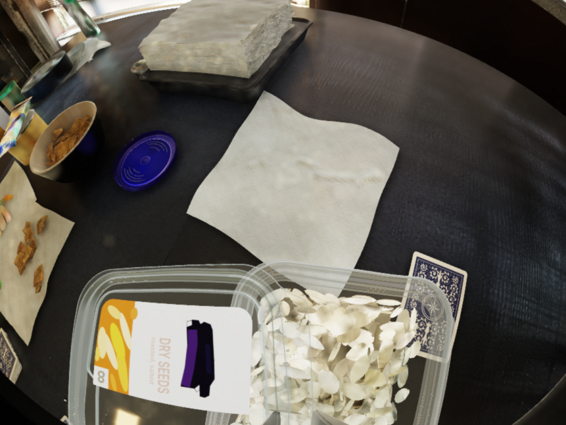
**Question:** Camera distance of the white napkin near [315, 186] in inches? Answer in JSON.
**Answer:** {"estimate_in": 9.7}

**Question:** How far left or right should I steer the arm to line up with the black tray near [183, 84] in inches? Answer in JSON. Count right as positive.
**Answer:** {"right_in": -5.0}

**Question:** How far should the end effector advance along its axis to be level with the black tray near [183, 84] in inches? Answer in JSON.
**Answer:** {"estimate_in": 10.3}

**Question:** How far left/right must the TCP travel to sit in line with the white napkin near [315, 186] in inches? Answer in JSON. Positive means right.
**Answer:** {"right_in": 1.2}

